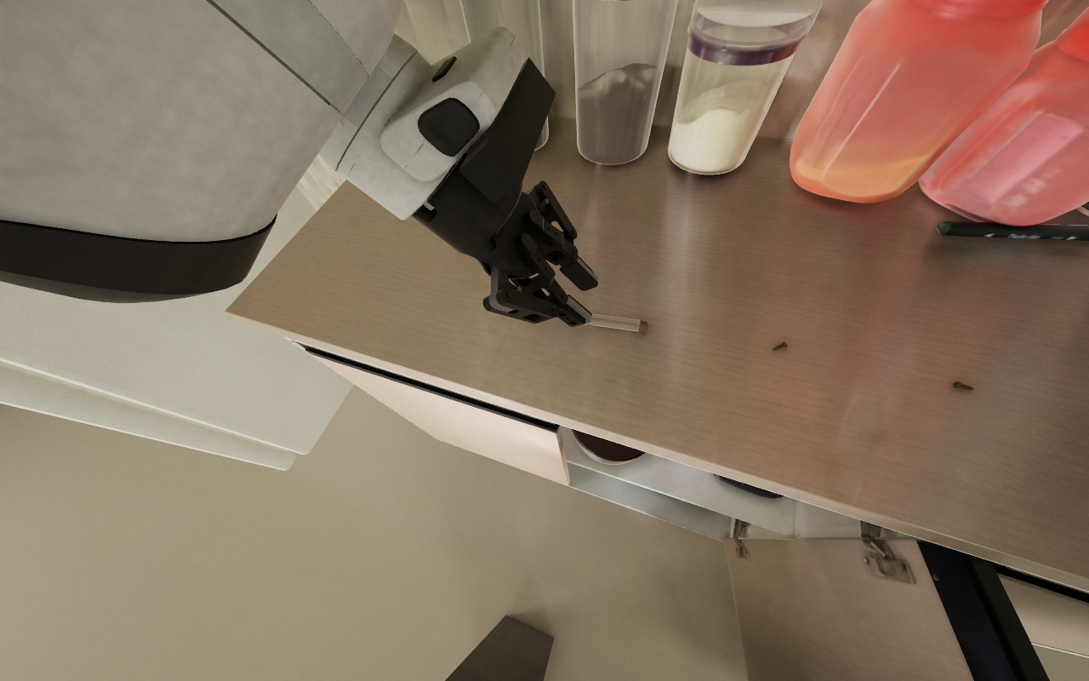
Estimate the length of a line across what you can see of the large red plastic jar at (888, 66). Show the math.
True span ≈ 15.0 cm
Edge pixels: (850, 29), (959, 135)
Span in the image = √((959 − 850)² + (135 − 29)²) = 152 px
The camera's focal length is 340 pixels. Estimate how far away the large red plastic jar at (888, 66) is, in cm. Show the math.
Depth = focal length × true span ÷ span in the image = 340 × 15.0 ÷ 152 = 33.6 cm
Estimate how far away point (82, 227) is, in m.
0.098
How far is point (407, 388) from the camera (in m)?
0.507
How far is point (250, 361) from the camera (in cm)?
92.0
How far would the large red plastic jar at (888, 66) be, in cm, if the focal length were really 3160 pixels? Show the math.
Depth = focal length × true span ÷ span in the image = 3160 × 15.0 ÷ 152 = 311.8 cm
